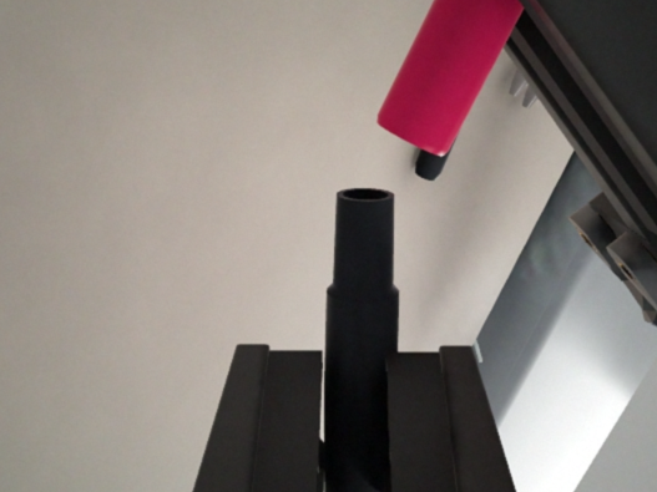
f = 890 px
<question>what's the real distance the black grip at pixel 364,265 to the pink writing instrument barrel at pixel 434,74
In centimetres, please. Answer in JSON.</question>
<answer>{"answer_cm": 2.7}</answer>
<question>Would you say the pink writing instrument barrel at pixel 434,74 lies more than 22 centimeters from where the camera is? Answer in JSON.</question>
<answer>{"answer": false}</answer>
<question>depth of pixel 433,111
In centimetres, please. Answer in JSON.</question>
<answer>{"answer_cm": 11.4}</answer>
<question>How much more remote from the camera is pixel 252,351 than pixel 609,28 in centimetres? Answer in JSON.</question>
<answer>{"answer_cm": 2.5}</answer>
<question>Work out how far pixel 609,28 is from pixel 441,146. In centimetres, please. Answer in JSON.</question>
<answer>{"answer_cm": 2.7}</answer>
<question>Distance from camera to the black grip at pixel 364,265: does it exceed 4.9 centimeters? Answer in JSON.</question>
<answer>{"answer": true}</answer>
